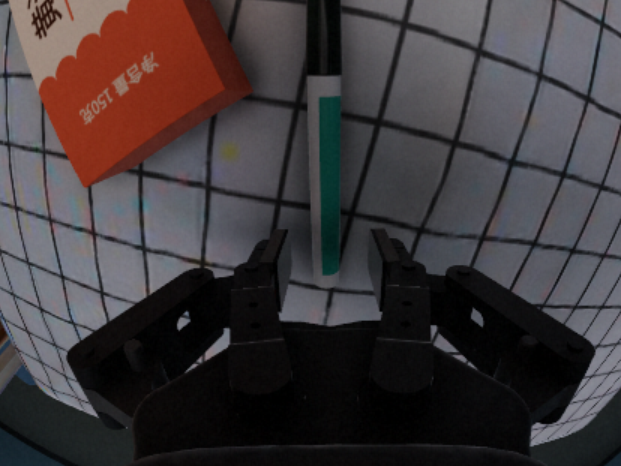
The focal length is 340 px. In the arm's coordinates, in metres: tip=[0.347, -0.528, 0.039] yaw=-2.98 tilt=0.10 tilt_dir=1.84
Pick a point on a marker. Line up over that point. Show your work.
Marker: pixel (326, 228)
Spot straight below the gripper: (329, 244)
Gap right in the picture ≈ -0.002 m
Gap up in the picture ≈ 0.008 m
Picture right, in the arm's axes = (cos(yaw), sin(yaw)) = (cos(-2.98), sin(-2.98)) = (-0.987, -0.161)
Picture up, in the arm's axes = (-sin(yaw), cos(yaw)) = (0.161, -0.987)
Move = gap right × picture right + gap up × picture up = -0.002 × (-0.987, -0.161) + 0.008 × (0.161, -0.987) = (0.003, -0.008) m
Target = tip + move = (0.347, -0.528) + (0.003, -0.008) = (0.350, -0.536) m
Length of the move = √(0.003² + (-0.008)²) = 0.009 m
Lined up before the move (within 0.02 m)? 0.009 < 0.02, so yes
